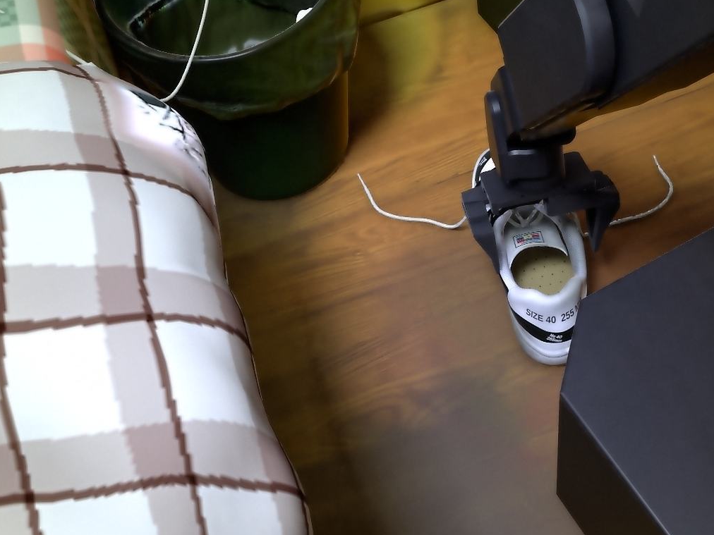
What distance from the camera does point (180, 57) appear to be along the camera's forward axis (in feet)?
3.200

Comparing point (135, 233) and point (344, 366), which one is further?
point (344, 366)

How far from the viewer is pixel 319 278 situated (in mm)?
1157

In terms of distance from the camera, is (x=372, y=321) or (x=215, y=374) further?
(x=372, y=321)

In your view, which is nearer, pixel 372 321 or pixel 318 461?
pixel 318 461

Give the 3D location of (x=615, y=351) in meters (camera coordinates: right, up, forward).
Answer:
(0.202, -0.066, 0.770)

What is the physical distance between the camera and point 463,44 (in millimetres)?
1339

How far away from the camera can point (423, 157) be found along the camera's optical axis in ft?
4.059

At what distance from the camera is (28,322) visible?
548mm

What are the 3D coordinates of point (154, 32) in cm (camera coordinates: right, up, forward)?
(-23.6, 27.4, 114.9)

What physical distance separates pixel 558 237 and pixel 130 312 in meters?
0.588

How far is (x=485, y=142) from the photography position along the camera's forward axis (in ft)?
4.055

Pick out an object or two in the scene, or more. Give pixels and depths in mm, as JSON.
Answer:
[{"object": "white shoelace", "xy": [409, 218], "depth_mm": 1180}]

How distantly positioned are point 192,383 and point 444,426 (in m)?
0.517

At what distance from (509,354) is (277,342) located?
0.852 feet

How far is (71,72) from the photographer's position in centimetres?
69.9

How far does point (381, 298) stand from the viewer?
112.8 cm

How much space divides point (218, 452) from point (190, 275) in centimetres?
13.0
